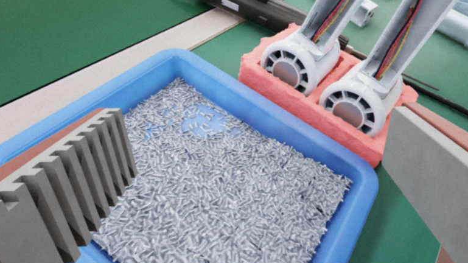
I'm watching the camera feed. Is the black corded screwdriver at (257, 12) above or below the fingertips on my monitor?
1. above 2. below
1.

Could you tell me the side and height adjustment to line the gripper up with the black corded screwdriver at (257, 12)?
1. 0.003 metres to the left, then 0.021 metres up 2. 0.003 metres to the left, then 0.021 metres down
1.

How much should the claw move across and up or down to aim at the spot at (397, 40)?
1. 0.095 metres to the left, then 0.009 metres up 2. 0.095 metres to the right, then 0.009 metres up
2.

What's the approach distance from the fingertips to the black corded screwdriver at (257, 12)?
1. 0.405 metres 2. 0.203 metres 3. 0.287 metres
3.

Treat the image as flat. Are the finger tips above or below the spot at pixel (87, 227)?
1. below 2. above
2.

